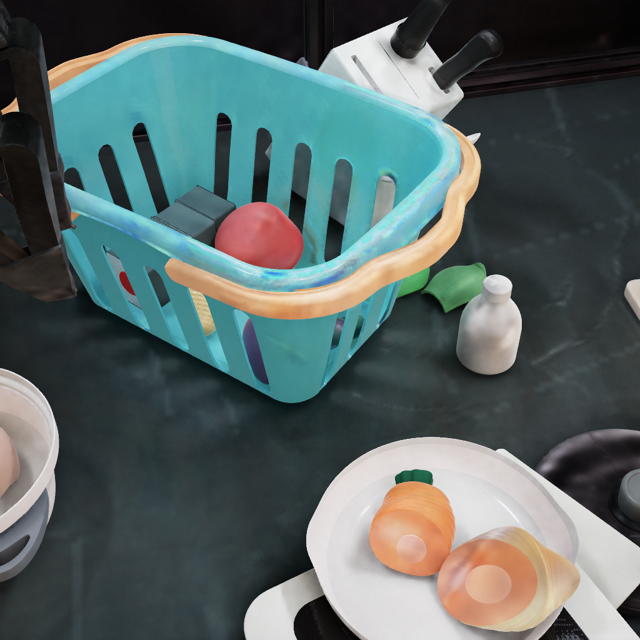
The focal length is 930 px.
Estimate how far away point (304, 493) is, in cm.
50.7
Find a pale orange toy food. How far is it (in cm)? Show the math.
Location: (514, 594)
Opposite edges: (454, 549), (549, 615)
Apparent size = sqrt((549 - 454)^2 + (615 - 549)^2) = 116 px
True size: about 5.1 cm
Distance from the camera = focal length * true size / apparent size = 930 * 5.1 / 116 = 40.9 cm
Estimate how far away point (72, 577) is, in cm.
47.1
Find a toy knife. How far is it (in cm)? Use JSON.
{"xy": [477, 51], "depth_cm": 56.7}
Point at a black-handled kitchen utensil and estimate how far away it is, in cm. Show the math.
Location: (423, 15)
Opposite edges: (408, 17), (430, 31)
Apparent size = sqrt((430 - 408)^2 + (31 - 17)^2) = 26 px
True size: about 1.7 cm
Distance from the camera = focal length * true size / apparent size = 930 * 1.7 / 26 = 60.8 cm
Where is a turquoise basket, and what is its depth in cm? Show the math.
Location: (151, 82)
Opposite edges: (156, 336), (300, 65)
Apparent size = sqrt((300 - 156)^2 + (336 - 65)^2) = 307 px
True size: about 19.1 cm
Distance from the camera = focal length * true size / apparent size = 930 * 19.1 / 307 = 57.9 cm
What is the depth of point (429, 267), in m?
0.643
